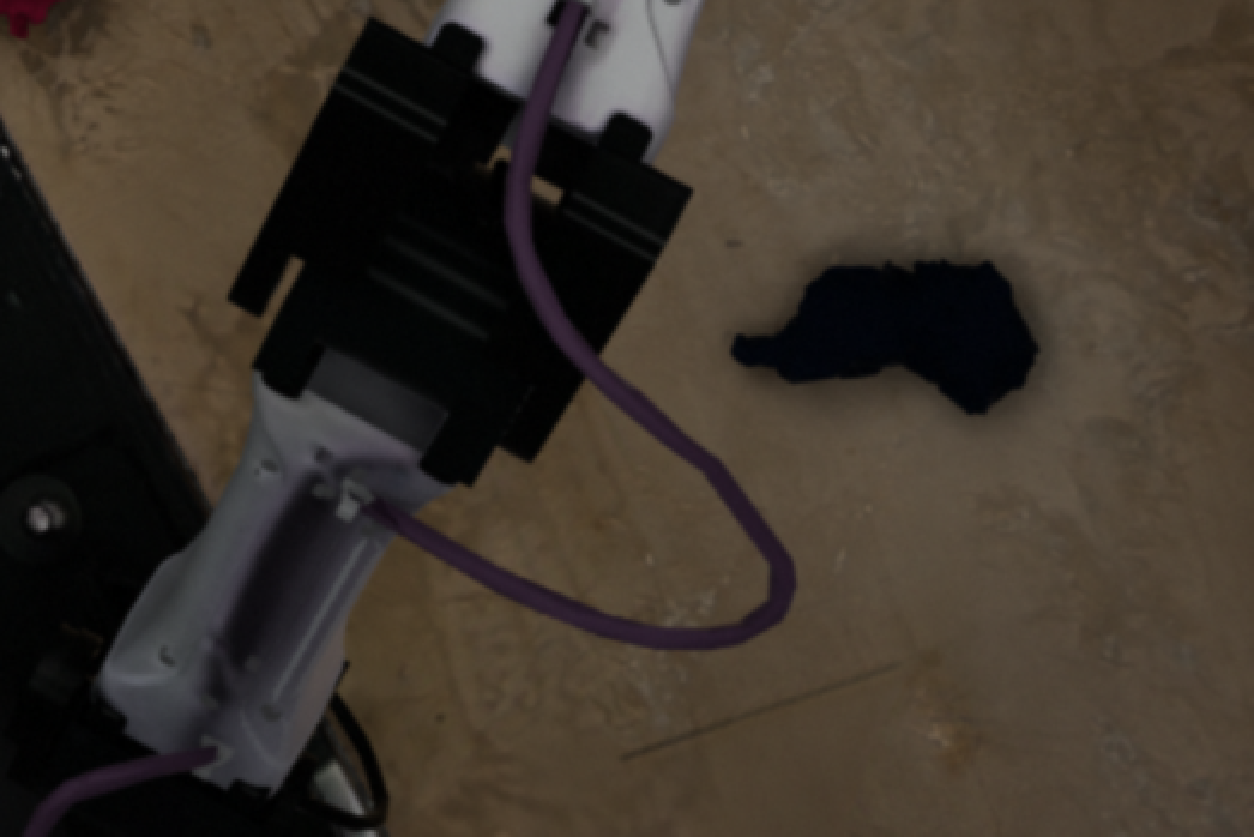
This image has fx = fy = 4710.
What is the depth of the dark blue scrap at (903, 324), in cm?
151.2
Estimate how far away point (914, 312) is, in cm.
151.3
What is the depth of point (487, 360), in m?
1.189
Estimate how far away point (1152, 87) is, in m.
1.530
